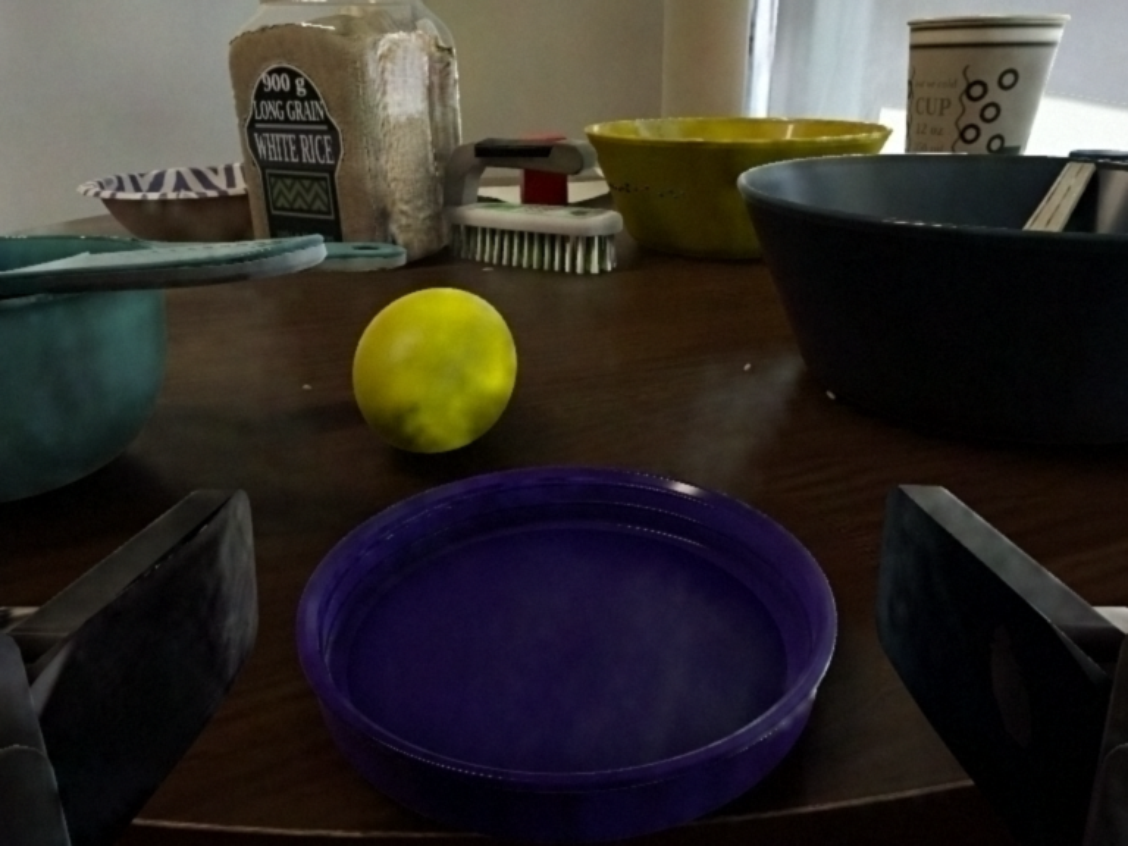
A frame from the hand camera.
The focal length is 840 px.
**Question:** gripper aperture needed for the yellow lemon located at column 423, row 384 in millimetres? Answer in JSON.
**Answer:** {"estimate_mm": 44}

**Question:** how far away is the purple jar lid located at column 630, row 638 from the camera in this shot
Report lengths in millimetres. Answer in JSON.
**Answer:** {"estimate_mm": 158}

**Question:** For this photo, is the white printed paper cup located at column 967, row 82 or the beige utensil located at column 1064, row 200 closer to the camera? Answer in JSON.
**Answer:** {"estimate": "beige utensil"}

